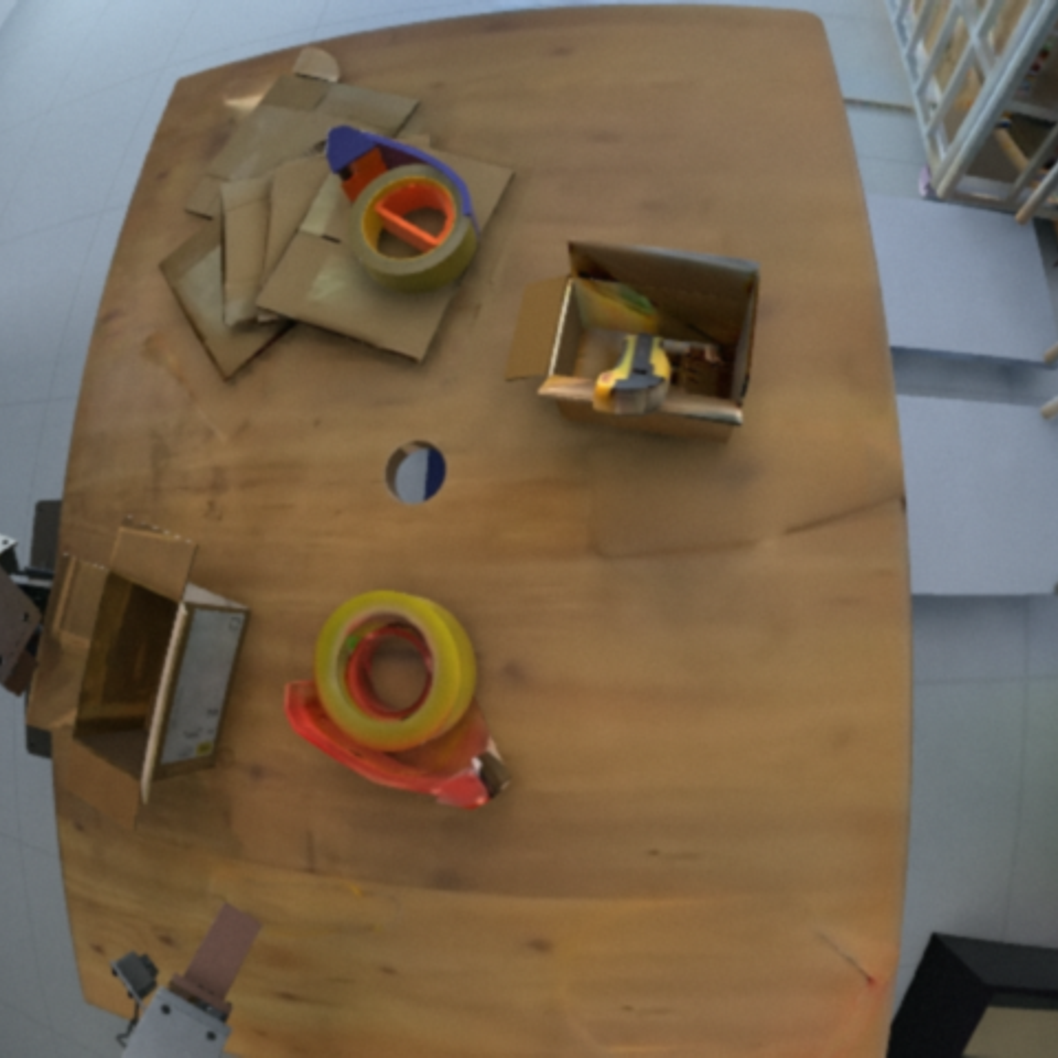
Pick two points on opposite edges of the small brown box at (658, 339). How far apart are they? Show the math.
True span ≈ 16.3 cm
Edges: (517, 319), (751, 353)
Span in the image = sqrt((751 - 517)^2 + (353 - 319)^2) = 236 px
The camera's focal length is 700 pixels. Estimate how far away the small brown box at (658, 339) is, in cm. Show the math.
Depth = focal length * true span / span in the image = 700 * 16.3 / 236 = 48.3 cm
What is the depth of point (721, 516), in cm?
51.9
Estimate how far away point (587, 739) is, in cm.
49.8
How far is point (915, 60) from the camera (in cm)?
133.9
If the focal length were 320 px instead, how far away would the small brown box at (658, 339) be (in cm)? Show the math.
Depth = focal length * true span / span in the image = 320 * 16.3 / 236 = 22.1 cm
